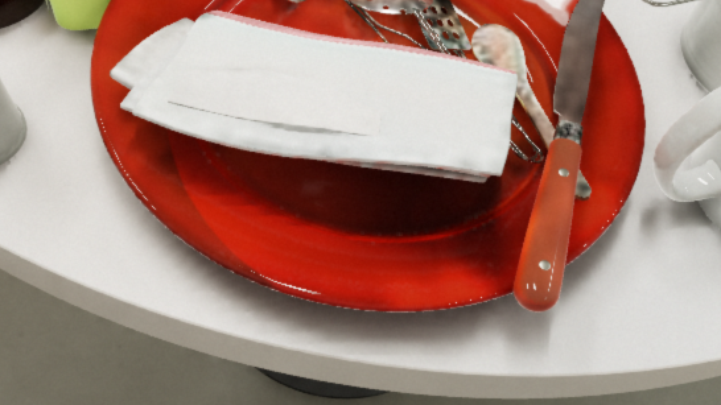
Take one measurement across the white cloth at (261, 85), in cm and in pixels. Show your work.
True size ≈ 16.5 cm
Endpoints: (121, 59), (510, 132)
Apparent size = √((510 − 121)² + (132 − 59)²) = 396 px
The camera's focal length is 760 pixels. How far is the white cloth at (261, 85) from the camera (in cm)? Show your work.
Distance = focal length × true size / apparent size = 760 × 16.5 / 396 = 31.7 cm
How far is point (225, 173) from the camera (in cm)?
33.0
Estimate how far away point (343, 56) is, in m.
0.338
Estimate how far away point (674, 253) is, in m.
0.351
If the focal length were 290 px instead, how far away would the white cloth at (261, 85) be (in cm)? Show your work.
Distance = focal length × true size / apparent size = 290 × 16.5 / 396 = 12.1 cm
